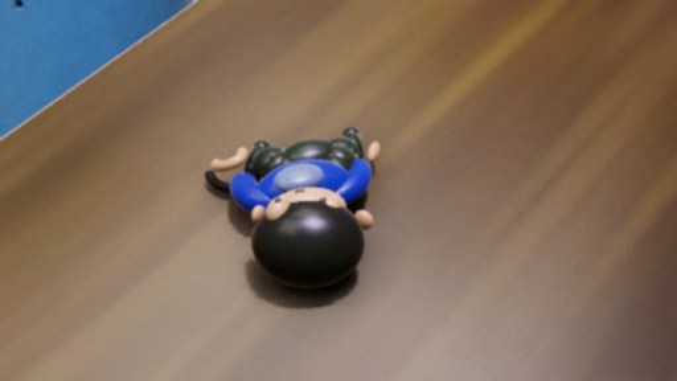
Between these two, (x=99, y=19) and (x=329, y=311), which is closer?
(x=329, y=311)

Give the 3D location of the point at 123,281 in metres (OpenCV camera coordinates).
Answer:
(-0.056, 0.024, 0.303)

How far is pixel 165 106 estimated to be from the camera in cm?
35.1

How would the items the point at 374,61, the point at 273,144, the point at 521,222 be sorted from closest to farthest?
the point at 521,222 → the point at 273,144 → the point at 374,61

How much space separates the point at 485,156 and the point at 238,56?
0.088m

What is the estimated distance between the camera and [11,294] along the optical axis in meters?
0.300

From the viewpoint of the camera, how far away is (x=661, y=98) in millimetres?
353

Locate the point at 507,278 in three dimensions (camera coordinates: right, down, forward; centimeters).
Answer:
(4.4, 2.3, 30.3)

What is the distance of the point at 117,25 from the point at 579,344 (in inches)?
14.25

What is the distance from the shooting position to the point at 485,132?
342 mm

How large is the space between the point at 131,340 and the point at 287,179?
0.057m

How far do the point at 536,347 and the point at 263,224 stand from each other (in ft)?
0.244

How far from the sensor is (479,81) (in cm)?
35.8

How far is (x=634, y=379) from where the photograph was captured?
281 mm

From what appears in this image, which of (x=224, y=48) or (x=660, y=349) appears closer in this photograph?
(x=660, y=349)

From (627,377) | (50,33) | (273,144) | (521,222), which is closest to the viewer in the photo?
(627,377)

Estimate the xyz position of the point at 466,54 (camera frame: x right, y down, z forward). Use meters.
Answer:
(0.041, -0.043, 0.367)

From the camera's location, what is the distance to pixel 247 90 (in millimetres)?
356

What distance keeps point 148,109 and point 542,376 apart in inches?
5.71

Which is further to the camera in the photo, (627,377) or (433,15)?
(433,15)

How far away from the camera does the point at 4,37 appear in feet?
1.853

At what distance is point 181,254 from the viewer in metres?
0.309

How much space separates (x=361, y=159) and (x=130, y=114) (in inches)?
3.01
